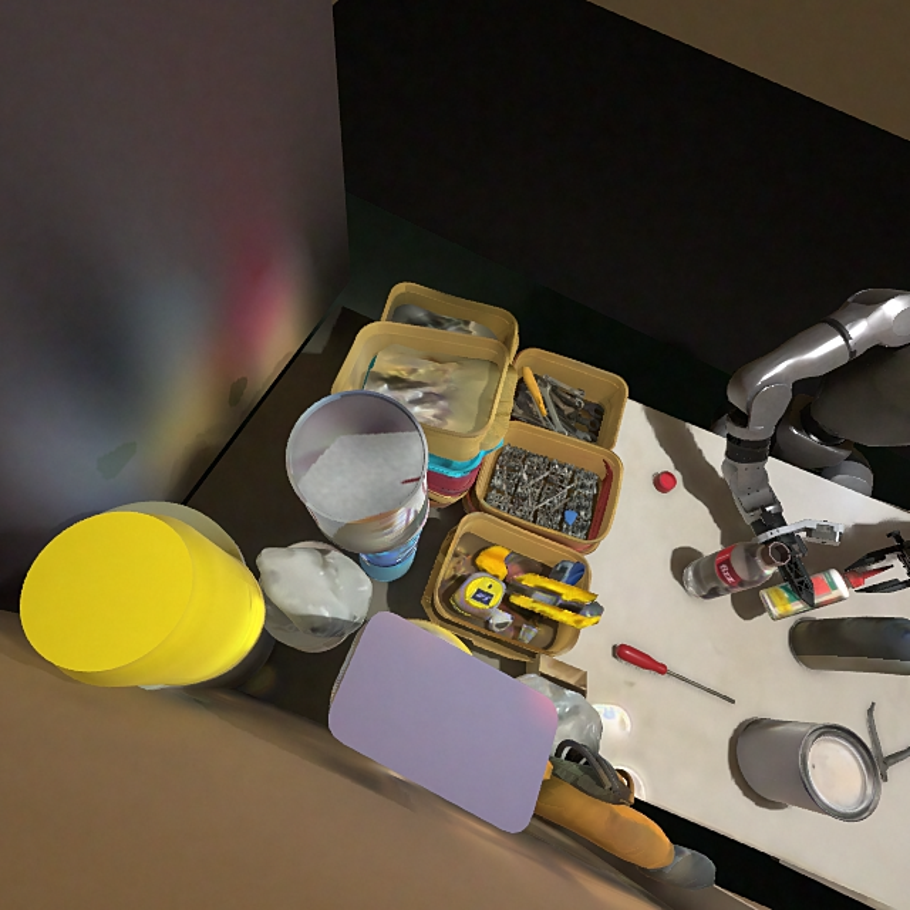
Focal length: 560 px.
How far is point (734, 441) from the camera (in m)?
0.83
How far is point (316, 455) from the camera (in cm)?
53.6
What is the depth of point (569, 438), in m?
0.86
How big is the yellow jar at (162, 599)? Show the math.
Physical size ≈ 19.0 cm
Opposite edges: (19, 599), (264, 599)
Size in the image = 264 - 19 = 245 px
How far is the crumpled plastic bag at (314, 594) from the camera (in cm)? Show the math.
Physical size ≈ 9.2 cm
Opposite edges: (314, 547), (314, 636)
Size in the image = 636 - 547 = 89 px
Depth = focal length * physical size / size in the image = 560 * 9.2 / 89 = 57.9 cm
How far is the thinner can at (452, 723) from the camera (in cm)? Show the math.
Physical size ≈ 16.3 cm
Opposite edges: (342, 664), (544, 773)
Size in the image = sqrt((544 - 342)^2 + (773 - 664)^2) = 230 px
Depth = focal length * physical size / size in the image = 560 * 16.3 / 230 = 39.7 cm
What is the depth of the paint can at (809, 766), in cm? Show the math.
Physical size ≈ 11.7 cm
Opposite edges: (798, 807), (822, 723)
Size in the image = sqrt((822 - 798)^2 + (807 - 723)^2) = 87 px
Depth = focal length * physical size / size in the image = 560 * 11.7 / 87 = 75.3 cm
